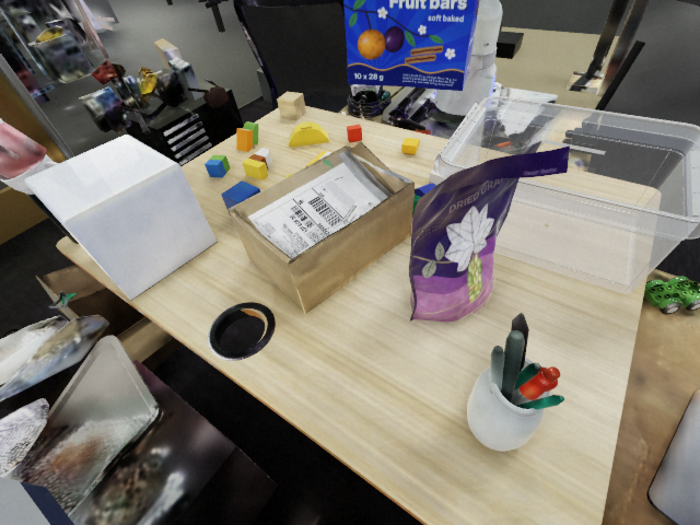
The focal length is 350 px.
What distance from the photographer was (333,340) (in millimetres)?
482

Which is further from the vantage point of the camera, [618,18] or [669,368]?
[618,18]

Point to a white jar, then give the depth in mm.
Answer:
(487, 426), 341 mm

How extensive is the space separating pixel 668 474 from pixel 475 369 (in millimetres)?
294

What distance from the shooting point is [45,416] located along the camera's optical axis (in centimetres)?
76.9

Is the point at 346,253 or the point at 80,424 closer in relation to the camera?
the point at 346,253

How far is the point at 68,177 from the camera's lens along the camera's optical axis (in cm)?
51.1

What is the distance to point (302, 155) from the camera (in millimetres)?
817

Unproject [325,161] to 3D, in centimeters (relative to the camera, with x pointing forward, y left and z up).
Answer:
(58.8, 4.1, 16.8)

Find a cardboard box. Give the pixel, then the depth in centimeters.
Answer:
[362, 211], 55.0 centimeters

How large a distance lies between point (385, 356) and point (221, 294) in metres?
0.272

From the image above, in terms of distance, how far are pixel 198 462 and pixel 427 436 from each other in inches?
25.61

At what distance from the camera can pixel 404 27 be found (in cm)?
49.4

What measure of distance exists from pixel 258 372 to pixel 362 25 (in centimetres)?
49.8

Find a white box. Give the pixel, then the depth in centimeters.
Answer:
(135, 231), 51.3 centimeters

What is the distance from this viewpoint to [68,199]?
0.472m

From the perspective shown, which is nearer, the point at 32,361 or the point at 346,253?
the point at 346,253

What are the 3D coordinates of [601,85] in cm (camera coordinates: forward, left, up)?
(97.0, -68.6, 48.3)

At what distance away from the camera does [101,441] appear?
85.0 centimetres

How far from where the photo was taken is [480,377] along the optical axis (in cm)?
35.8
